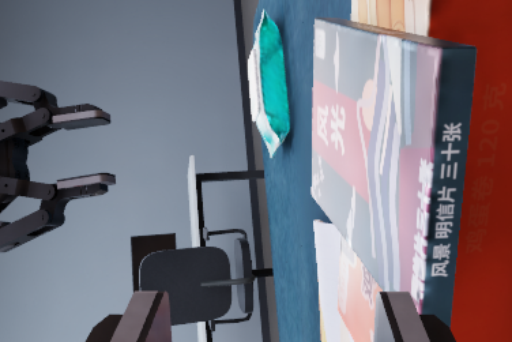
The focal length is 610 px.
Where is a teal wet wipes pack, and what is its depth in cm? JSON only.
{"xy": [271, 120], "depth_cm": 91.9}
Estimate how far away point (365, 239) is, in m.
0.253
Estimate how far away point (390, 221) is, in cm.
22.4
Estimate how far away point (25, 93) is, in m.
0.461
